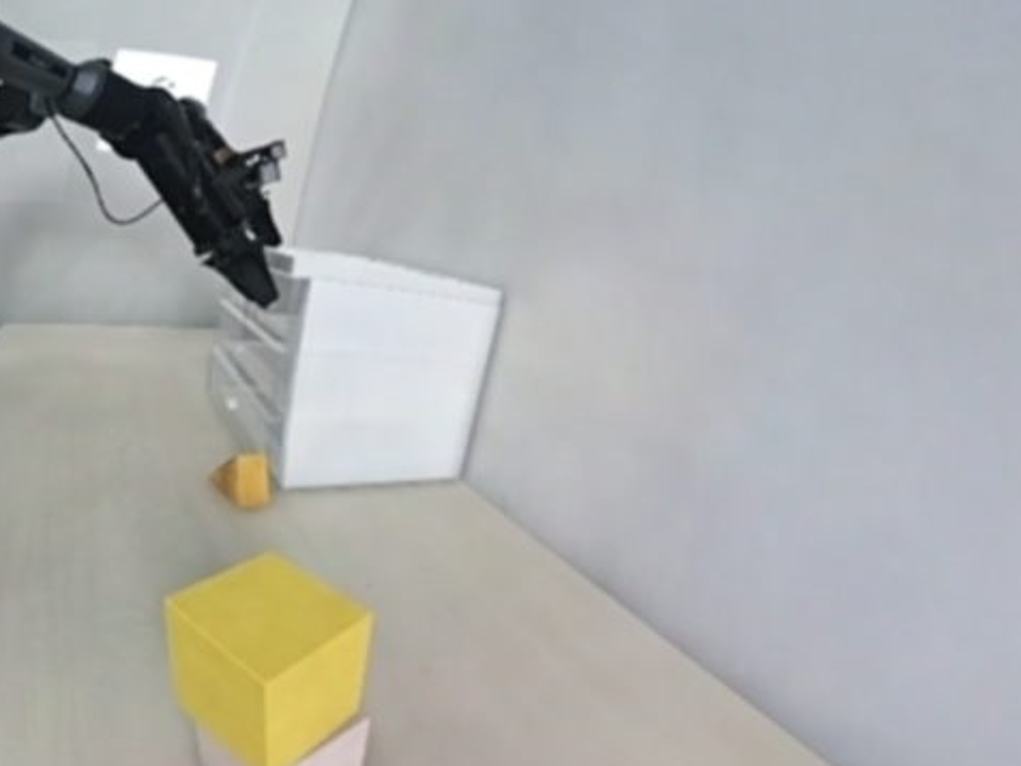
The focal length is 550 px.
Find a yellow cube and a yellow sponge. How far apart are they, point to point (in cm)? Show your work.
Yellow cube: at (230, 668), depth ≈ 17.1 cm
Yellow sponge: at (254, 475), depth ≈ 50.0 cm
Offset across the image ≈ 13.7 cm
Depth offset = 50.0 - 17.1 = 32.9 cm
Straight-line distance = √(offset across the image² + depth offset²) = √(13.7² + 32.9²) = 35.6 cm
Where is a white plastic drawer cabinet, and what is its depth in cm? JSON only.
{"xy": [380, 402], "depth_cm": 57.8}
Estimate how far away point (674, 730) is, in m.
0.34
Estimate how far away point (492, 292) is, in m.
0.60
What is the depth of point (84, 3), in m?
0.68
